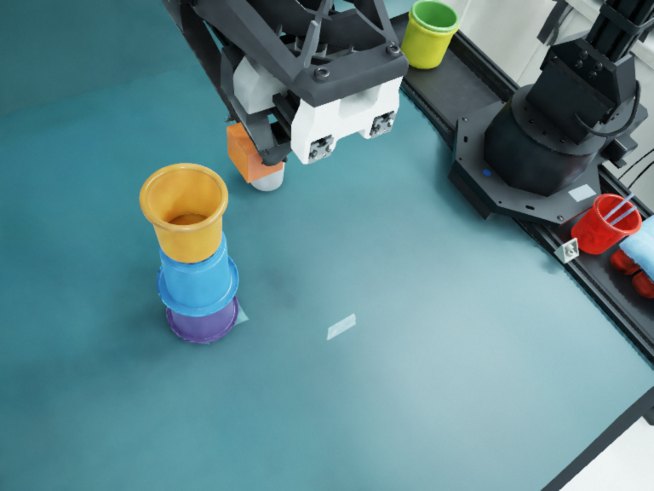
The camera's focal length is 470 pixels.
Distance between the spot at pixel (404,182) and the dark red toy located at (623,259) please
Tell me briefly.
About 11.7 inches, straight-line.

Give an estimate of the distance between the orange cup located at (194,214) and the yellow cup located at (428,45). Tell me briefly.
Estimated: 20.7 inches.

Measured from the camera, is the dark red toy located at (623,259) farther than the yellow cup located at (428,45)?
No.

Let me know the depth of the orange cup located at (194,214). Answer in a sentence.
Its depth is about 15.5 inches.

How far away does the spot at pixel (571,5) sit from the point where this was shot? Tell me briefly.
Roughly 41.8 inches.

How far away does the spot at pixel (415,49) sit from the point where this was shot? Answer in a sentence.
It's about 29.7 inches away.

Need depth of the spot at pixel (414,111) from the camera. Answer in a sentence.
I'd say 28.0 inches.

I'd like the distance from the camera to the spot at pixel (370,154). Tell me briefly.
Roughly 26.2 inches.

